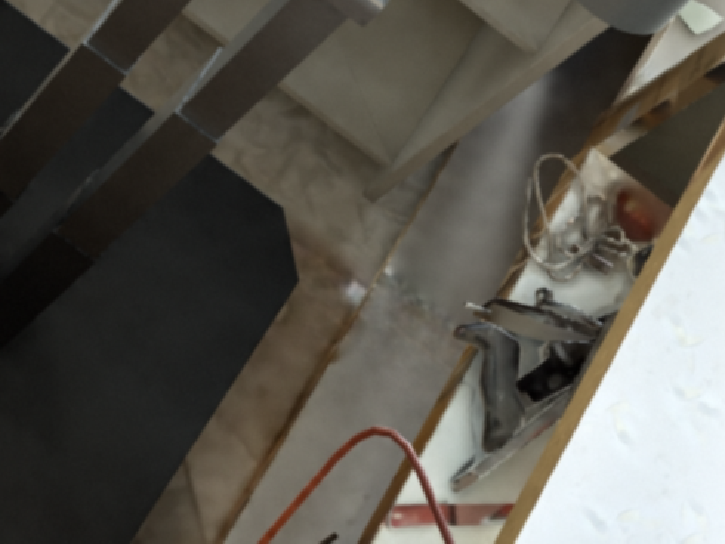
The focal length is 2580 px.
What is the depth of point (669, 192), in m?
3.407
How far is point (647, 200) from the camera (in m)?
2.638
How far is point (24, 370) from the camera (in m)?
2.747
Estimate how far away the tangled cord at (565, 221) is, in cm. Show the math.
Physical size ≈ 10.5 cm
Edges: (534, 169), (588, 260)
Size in the image = √((588 − 534)² + (260 − 169)²) = 106 px
Depth = focal length × physical size ÷ size in the image = 2580 × 10.5 ÷ 106 = 255.6 cm
